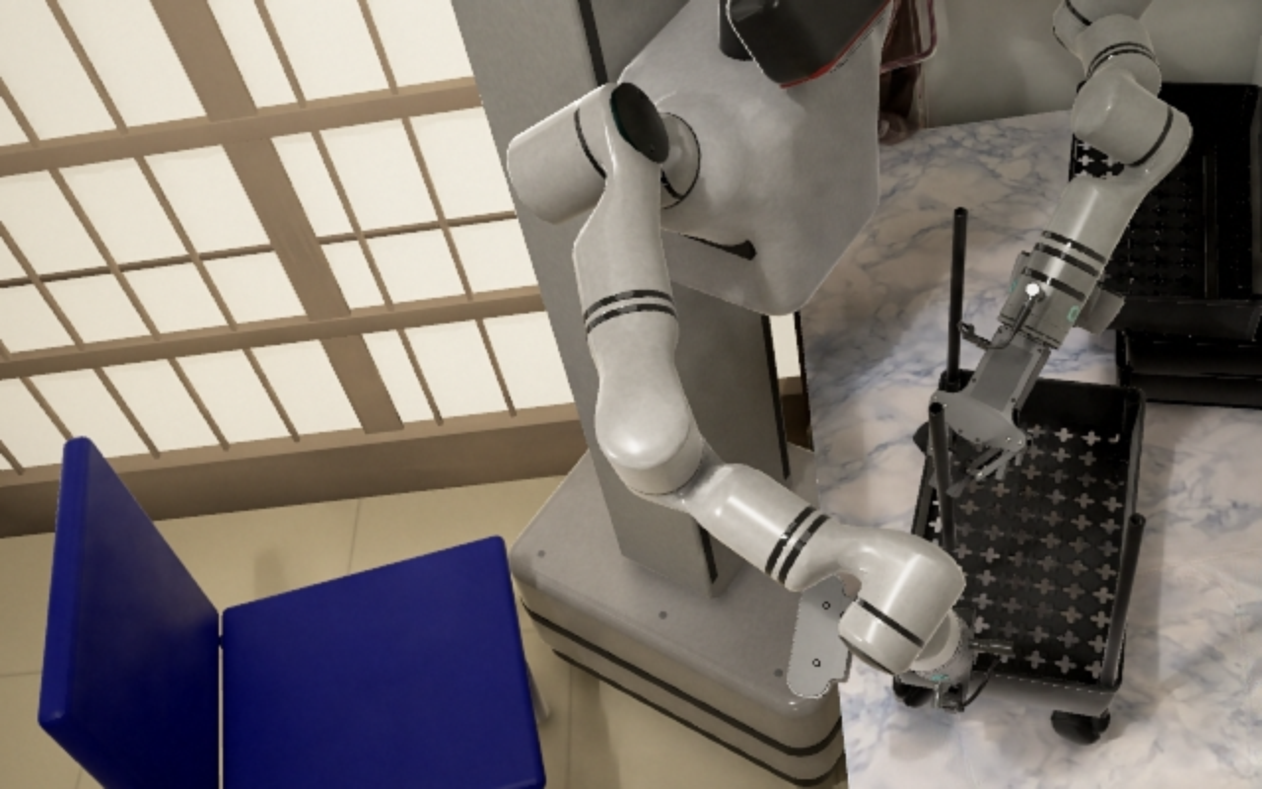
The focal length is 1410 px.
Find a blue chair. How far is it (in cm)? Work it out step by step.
Pixel: (133, 659)
Edge pixels: (47, 607), (524, 653)
Span in pixels = √((524 − 47)² + (653 − 607)²) = 479 px
Physical span ≈ 58.6 cm
Distance from the camera = focal length × physical span / span in pixels = 1410 × 58.6 / 479 = 172.5 cm
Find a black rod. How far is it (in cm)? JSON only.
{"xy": [941, 436], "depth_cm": 108.7}
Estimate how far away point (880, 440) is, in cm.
156.4
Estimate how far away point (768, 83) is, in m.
1.224
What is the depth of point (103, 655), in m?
1.507
